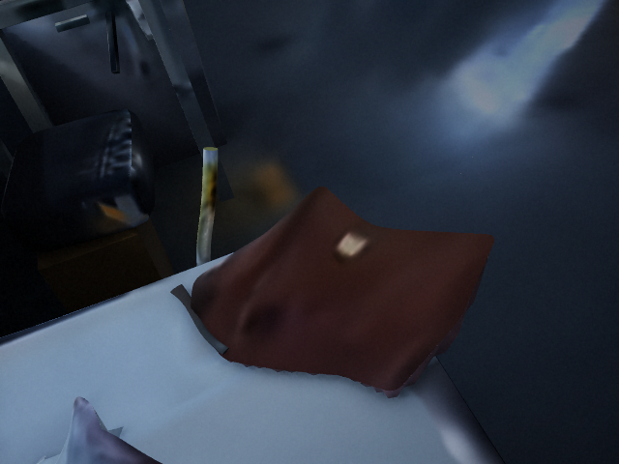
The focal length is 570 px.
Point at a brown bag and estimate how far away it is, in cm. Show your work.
Position in the image: (348, 278)
Endpoints: (223, 259), (461, 327)
Size in pixels = √((461 - 223)² + (327 - 259)²) = 248 px
Actual size ≈ 32.3 cm
Distance = focal length · actual size / size in pixels = 570 · 32.3 / 248 = 74.2 cm
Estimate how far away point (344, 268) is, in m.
0.690
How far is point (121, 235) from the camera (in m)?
1.354
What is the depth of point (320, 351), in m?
0.679
